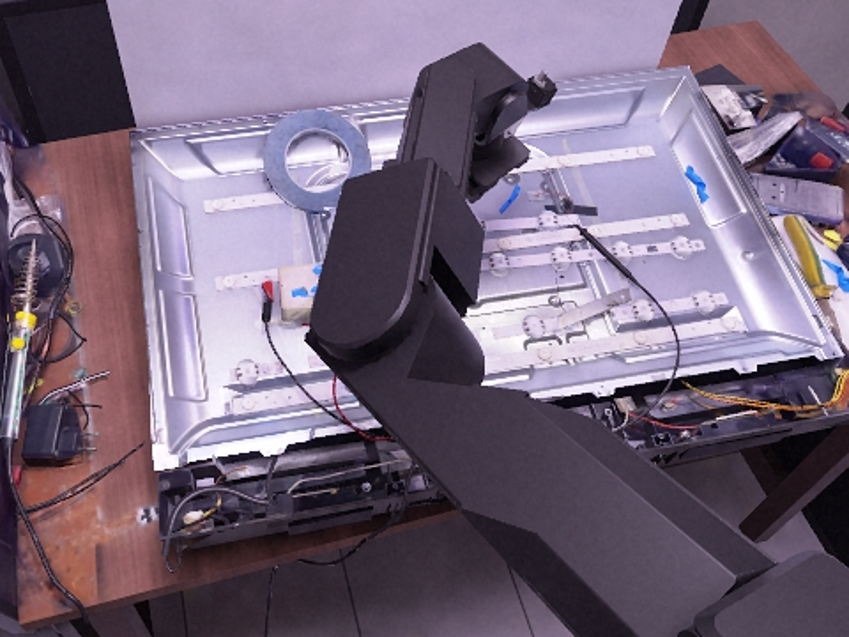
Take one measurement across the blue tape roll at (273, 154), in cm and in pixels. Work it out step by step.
Real size: about 13.3 cm
Edge pixels: (277, 195), (349, 120)
Apparent size = sqrt((349 - 277)^2 + (195 - 120)^2) = 104 px
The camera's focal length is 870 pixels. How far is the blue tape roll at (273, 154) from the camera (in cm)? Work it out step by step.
Depth = focal length * real size / apparent size = 870 * 13.3 / 104 = 111.3 cm
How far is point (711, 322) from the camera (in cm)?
97.3
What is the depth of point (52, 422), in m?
0.93
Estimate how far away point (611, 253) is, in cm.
100.7
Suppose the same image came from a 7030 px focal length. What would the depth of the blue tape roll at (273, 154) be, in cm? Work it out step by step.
Depth = focal length * real size / apparent size = 7030 * 13.3 / 104 = 899.0 cm
